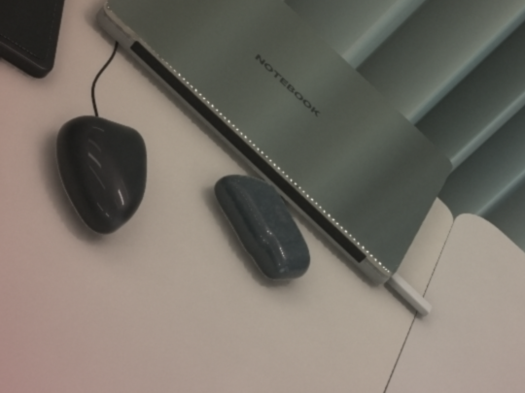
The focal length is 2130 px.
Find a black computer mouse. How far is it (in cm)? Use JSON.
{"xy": [94, 186], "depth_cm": 134.1}
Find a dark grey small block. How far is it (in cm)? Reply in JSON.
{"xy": [276, 228], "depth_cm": 145.7}
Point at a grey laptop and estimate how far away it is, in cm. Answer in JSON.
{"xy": [303, 94], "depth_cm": 161.9}
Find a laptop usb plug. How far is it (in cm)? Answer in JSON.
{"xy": [414, 300], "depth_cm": 155.6}
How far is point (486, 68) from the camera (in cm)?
329.6
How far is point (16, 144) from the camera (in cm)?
135.9
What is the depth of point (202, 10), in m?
1.596
